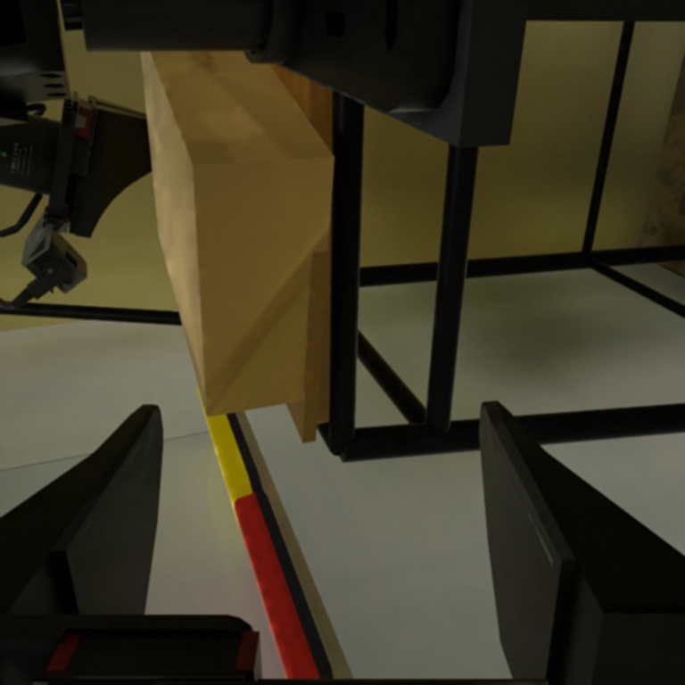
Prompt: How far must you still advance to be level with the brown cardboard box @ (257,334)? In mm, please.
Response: The brown cardboard box @ (257,334): 206mm.

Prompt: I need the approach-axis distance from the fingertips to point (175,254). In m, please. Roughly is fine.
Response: Approximately 0.29m.

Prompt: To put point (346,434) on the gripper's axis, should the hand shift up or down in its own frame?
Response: The gripper should go down.

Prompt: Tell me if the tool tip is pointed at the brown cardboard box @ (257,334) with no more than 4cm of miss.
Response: No.

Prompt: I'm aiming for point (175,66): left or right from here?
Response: Point (175,66)? left.

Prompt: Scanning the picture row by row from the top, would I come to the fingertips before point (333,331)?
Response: No.

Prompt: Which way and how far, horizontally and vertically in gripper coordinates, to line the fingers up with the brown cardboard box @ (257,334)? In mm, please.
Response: Move 44mm left and 46mm down.

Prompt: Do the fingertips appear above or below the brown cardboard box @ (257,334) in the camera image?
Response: The fingertips appear below the brown cardboard box @ (257,334) in the camera image.

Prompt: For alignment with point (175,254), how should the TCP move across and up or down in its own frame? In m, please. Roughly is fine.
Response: Move 0.11m left and 0.02m down.

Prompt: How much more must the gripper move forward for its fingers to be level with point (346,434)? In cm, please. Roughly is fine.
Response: 24cm along the approach axis.

